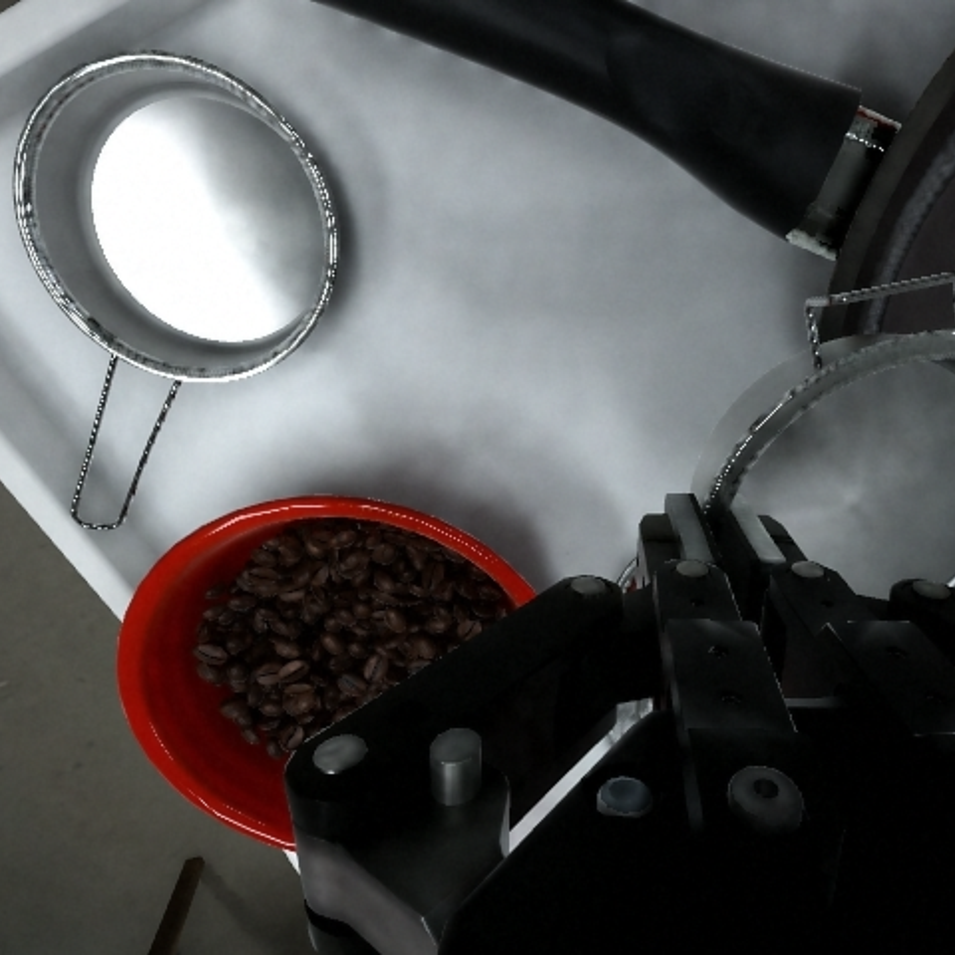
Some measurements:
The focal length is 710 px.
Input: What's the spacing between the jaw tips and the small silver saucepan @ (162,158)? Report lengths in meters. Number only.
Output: 0.22
